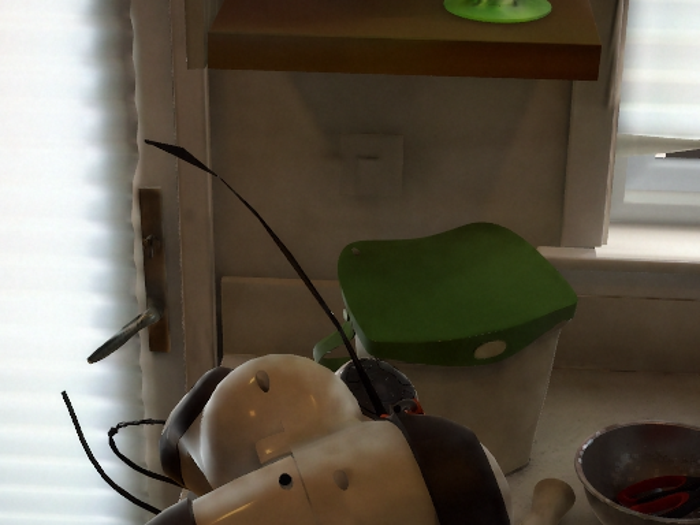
Compute the norm of the vector from the rolling pin near (555, 495) to the point at (462, 185).
(A) 0.81 meters (B) 0.24 meters (C) 0.44 meters
Answer: C
Which sits in front relative to the camera, the point at (260, 290) or the point at (543, 33)?
(A) the point at (543, 33) (B) the point at (260, 290)
Answer: A
Depth check: which is nearer the camera, the rolling pin near (555, 495) or the point at (669, 341)?
(A) the rolling pin near (555, 495) (B) the point at (669, 341)
Answer: A
the depth at the point at (591, 383)?
(A) 1.16 meters (B) 1.92 meters (C) 0.70 meters (D) 0.42 meters
Answer: B
Work out how far the point at (330, 162) is from the camera's viewpoint.
(A) 3.50 meters (B) 1.88 meters
Answer: B
What's the length of the vector from the point at (330, 162) to the point at (669, 341)?
(A) 0.15 meters (B) 0.49 meters (C) 0.22 meters (D) 0.33 meters
Answer: B
Measure how far the point at (591, 383) and the point at (543, 33) are from each other.
(A) 0.59 meters (B) 0.27 meters
Answer: A
Please tell me the depth of the point at (462, 185) as seen from the camera.
(A) 3.49 meters (B) 1.88 meters (C) 6.47 meters
Answer: B
